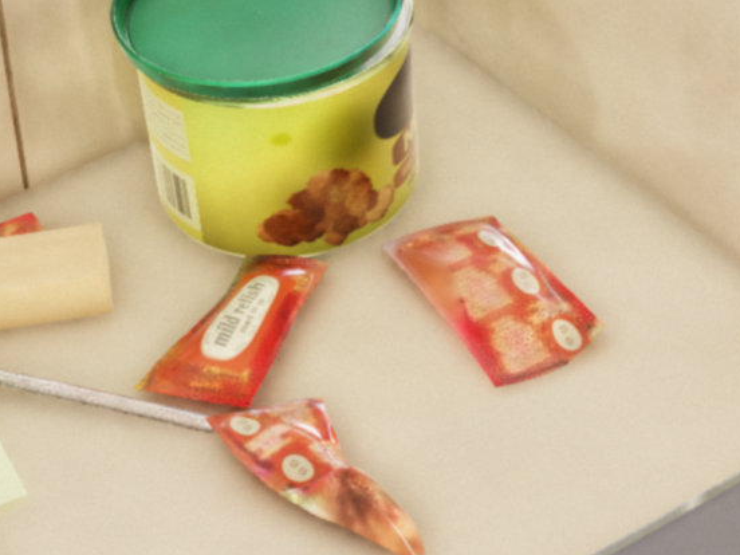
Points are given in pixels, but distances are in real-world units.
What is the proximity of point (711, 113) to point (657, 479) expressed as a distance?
0.364 ft

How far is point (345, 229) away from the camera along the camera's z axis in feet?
1.956

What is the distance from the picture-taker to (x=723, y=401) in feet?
1.781

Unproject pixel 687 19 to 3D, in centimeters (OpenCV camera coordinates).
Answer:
(8.9, -7.3, 55.7)

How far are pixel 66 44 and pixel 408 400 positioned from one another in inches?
6.38

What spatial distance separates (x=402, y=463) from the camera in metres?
0.533

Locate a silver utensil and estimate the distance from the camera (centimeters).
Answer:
[74, 390], 55.5 centimeters

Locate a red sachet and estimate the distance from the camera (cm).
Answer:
[489, 302], 57.1 cm

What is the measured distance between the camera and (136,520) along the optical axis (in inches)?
20.63

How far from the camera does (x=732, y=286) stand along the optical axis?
0.577 metres

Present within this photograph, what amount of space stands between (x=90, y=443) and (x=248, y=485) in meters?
0.049

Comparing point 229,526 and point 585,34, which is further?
point 585,34

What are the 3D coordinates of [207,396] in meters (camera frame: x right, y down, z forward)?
(-0.045, 0.033, 0.549)

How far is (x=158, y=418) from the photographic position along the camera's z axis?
54.8cm

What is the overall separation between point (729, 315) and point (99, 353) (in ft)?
0.598

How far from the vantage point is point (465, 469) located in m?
0.530

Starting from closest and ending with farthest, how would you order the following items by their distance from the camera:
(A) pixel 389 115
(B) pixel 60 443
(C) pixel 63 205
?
(B) pixel 60 443 < (A) pixel 389 115 < (C) pixel 63 205

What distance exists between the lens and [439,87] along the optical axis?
0.660 m

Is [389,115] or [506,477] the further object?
[389,115]
